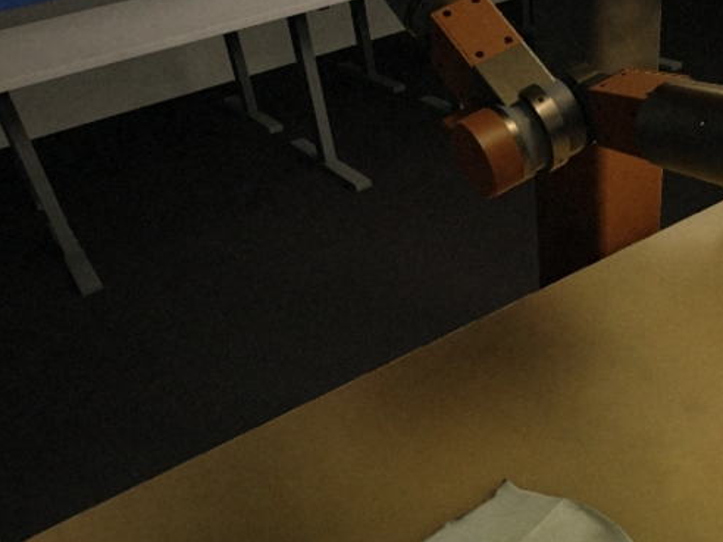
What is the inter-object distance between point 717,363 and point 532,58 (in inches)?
16.43

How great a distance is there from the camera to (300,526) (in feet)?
2.312

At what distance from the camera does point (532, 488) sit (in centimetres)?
68.7

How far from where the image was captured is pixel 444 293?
232.8 cm

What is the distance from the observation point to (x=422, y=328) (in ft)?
7.196

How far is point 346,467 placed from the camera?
0.757 meters

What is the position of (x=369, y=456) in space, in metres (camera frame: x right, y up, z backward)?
(0.014, -0.188, -0.765)

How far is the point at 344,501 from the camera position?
72.0 cm

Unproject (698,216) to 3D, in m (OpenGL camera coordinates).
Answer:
(0.484, 0.076, -1.039)

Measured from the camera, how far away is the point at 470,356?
34.23 inches

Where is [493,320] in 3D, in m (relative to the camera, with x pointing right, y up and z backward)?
(0.167, -0.062, -0.920)

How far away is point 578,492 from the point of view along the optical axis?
67.1 cm

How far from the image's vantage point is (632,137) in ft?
1.675
